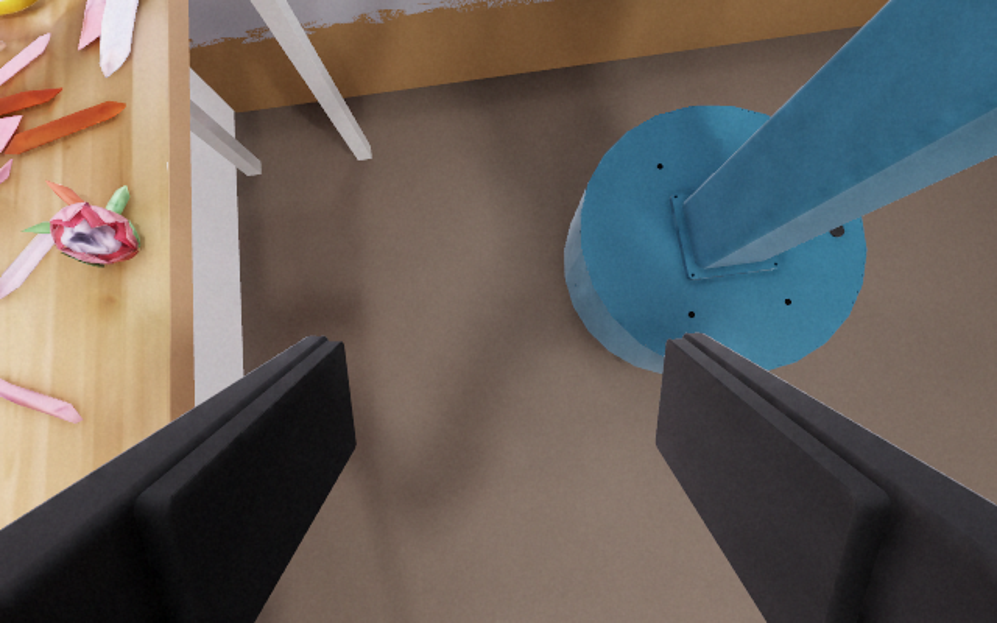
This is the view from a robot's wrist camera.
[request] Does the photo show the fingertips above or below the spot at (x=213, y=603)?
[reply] In the photo, the fingertips are above the spot at (x=213, y=603).
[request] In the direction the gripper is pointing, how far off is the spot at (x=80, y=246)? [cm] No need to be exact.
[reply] That'd be 22cm.
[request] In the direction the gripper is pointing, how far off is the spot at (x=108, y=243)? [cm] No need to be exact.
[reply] That'd be 23cm.
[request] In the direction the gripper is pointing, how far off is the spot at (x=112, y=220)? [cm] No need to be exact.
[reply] That'd be 24cm.
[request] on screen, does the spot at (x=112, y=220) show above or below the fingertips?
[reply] The spot at (x=112, y=220) appears above the fingertips in the photo.
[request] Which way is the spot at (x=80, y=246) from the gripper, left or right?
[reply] Left, judging by the image.
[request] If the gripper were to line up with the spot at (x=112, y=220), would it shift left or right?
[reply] The answer is left.
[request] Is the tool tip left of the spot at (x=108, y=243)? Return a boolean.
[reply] False
